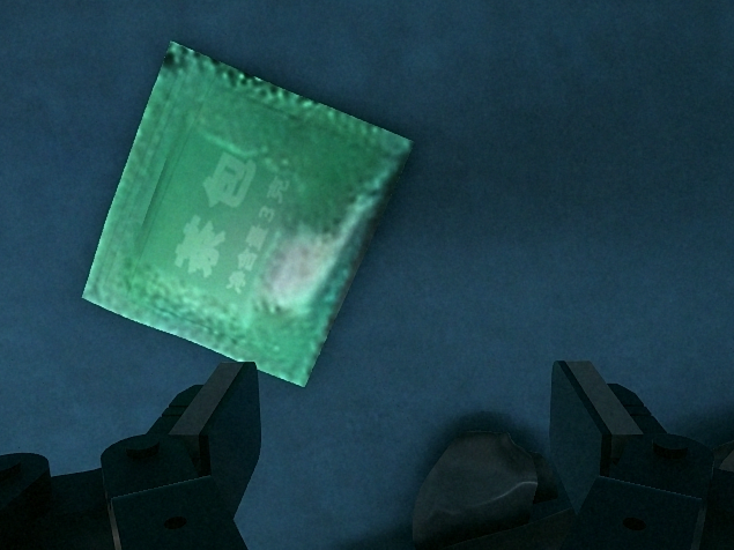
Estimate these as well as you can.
**Question:** For a straight-on approach to point (472,539), what lateral and vertical repositioning does the gripper need first?
**Answer:** 25mm to the right and 92mm down

**Question:** I need to center on the green flat packet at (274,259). Shift left or right?
**Answer:** Left

**Question:** In this picture, how far from the camera is the green flat packet?
**Answer:** About 245mm

**Question:** What advance is still needed to bring the fingertips level with point (206,195)?
**Answer:** About 98mm

**Question:** What's the distance from the claw tips to point (235,118)?
**Answer:** About 130mm

